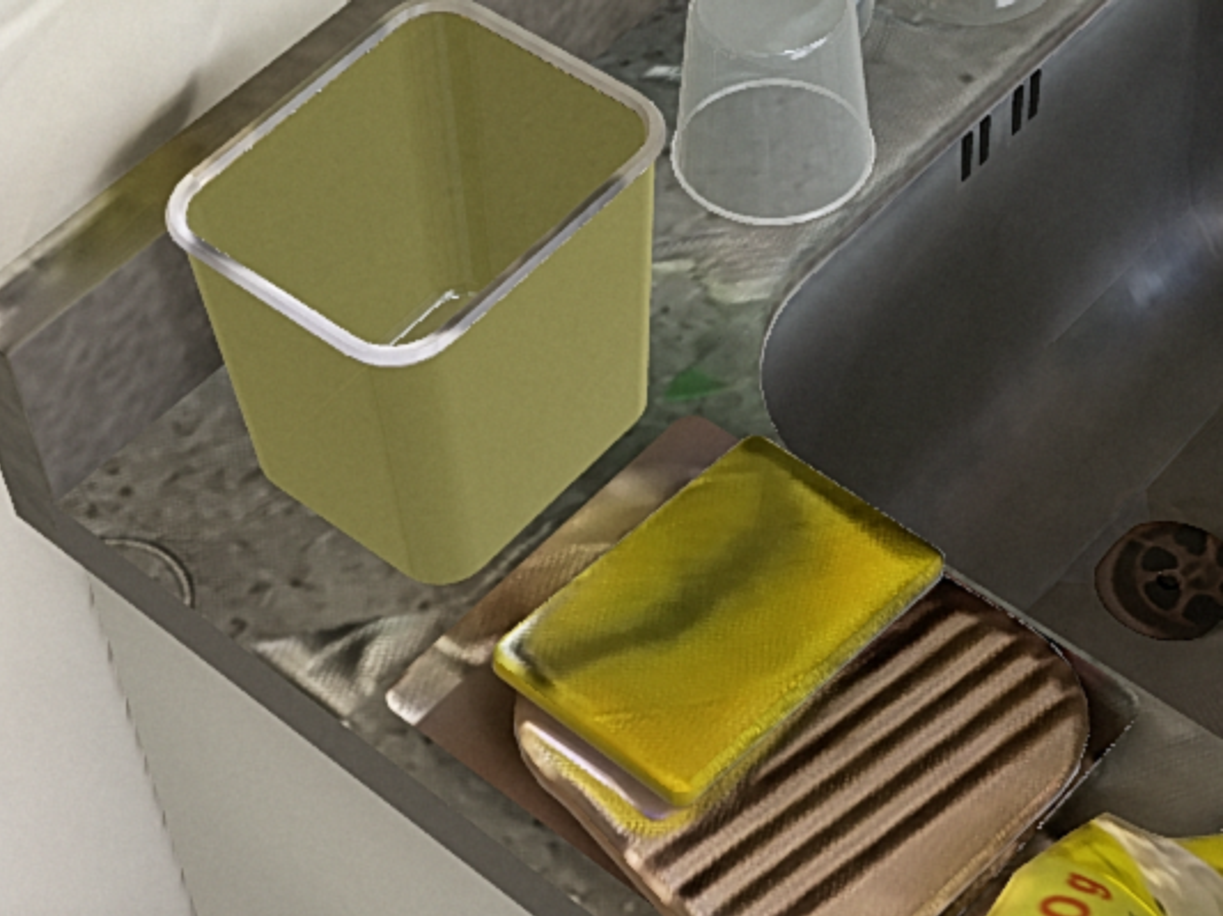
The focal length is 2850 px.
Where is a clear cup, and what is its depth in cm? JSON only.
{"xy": [799, 143], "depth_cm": 94.4}
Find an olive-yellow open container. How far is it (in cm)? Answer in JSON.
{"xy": [478, 161], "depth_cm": 91.3}
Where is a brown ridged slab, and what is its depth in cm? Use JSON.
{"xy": [914, 747], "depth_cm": 78.8}
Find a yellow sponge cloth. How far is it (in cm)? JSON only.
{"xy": [779, 561], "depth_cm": 82.3}
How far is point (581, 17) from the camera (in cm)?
100.5
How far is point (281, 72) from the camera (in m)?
0.929
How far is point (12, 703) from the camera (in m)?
1.009
